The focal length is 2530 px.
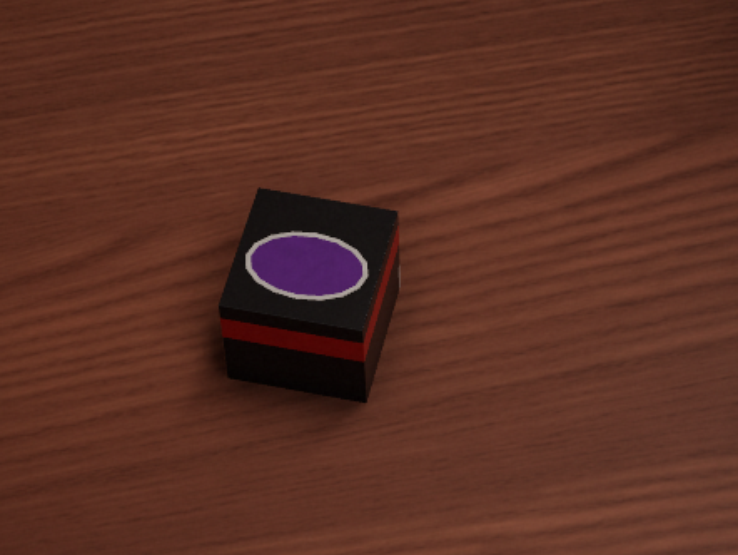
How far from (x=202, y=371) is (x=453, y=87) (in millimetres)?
133

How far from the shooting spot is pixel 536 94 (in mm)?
805

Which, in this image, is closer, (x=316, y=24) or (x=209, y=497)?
(x=209, y=497)

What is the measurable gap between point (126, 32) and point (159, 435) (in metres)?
0.159

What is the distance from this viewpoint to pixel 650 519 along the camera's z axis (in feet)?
2.325

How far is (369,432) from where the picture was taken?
729 mm

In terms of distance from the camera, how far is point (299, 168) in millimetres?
790

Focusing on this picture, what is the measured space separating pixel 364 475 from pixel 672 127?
16.0 centimetres

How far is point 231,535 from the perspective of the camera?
0.709m

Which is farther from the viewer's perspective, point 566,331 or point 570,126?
point 570,126

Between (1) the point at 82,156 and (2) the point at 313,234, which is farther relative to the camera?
(1) the point at 82,156

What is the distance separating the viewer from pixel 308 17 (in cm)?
82.8

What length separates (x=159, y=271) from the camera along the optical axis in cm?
76.7

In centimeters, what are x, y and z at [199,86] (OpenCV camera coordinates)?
(-5.4, -6.1, 81.1)

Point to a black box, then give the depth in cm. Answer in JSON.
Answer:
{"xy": [279, 303], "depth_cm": 71.2}

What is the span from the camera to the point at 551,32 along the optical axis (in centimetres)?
82.1

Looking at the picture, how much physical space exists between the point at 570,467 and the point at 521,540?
0.028 m

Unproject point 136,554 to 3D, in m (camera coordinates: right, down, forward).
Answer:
(-0.065, 0.077, 0.707)
